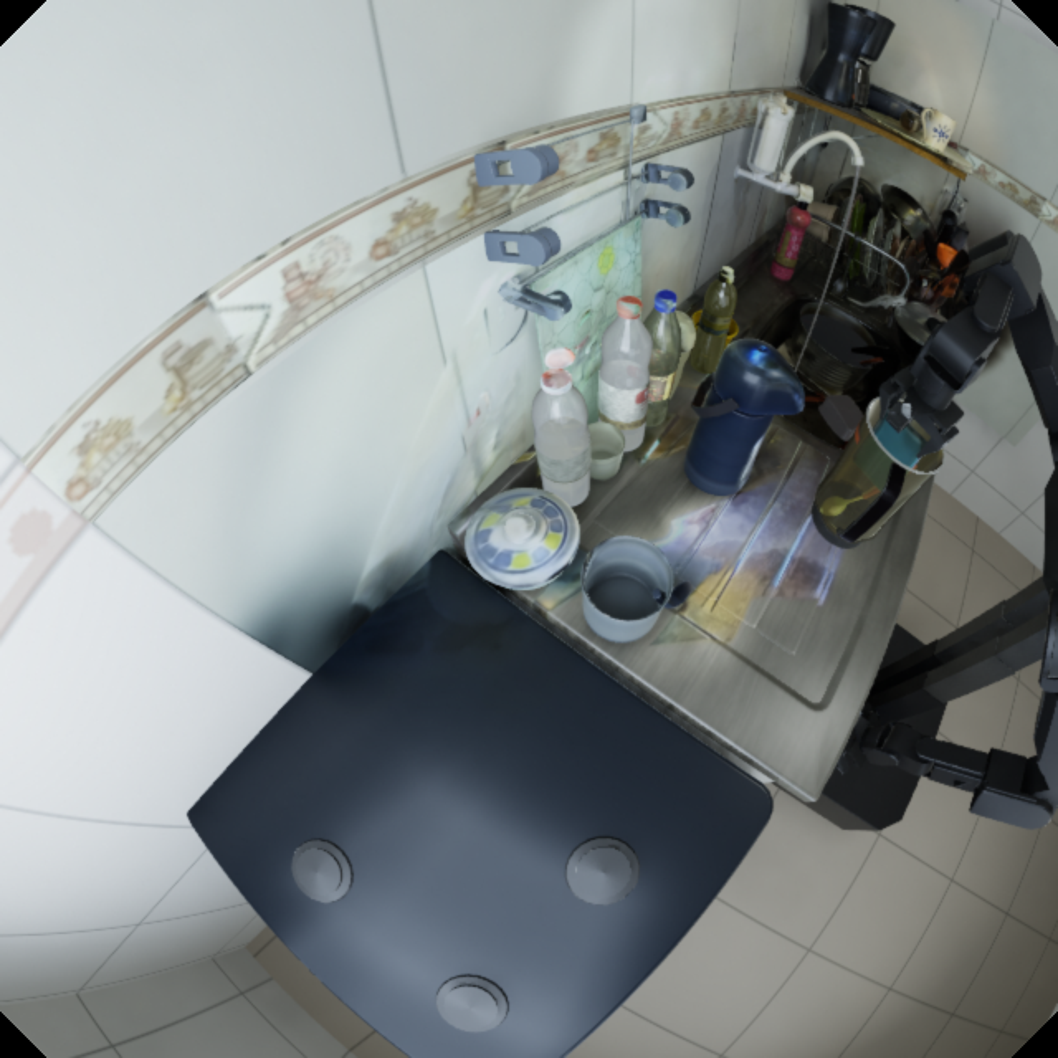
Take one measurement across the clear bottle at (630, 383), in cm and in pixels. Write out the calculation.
Actual span ≈ 7.8 cm
Endpoints: (598, 381), (649, 385)
Span in pixels = √((649 − 598)² + (385 − 381)²) = 51 px
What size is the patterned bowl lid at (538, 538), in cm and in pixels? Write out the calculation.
Actual span ≈ 16.0 cm
Endpoints: (464, 538), (580, 538)
Span in pixels = 580 − 464 = 116 px
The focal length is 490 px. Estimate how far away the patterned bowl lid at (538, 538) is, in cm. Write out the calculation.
Distance = focal length × actual span / span in pixels = 490 × 16.0 / 116 = 67.6 cm
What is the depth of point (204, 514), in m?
0.36
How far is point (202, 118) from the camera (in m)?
0.17
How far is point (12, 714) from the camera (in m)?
0.24
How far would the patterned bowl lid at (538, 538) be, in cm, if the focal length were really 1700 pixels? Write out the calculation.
Distance = focal length × actual span / span in pixels = 1700 × 16.0 / 116 = 234.5 cm
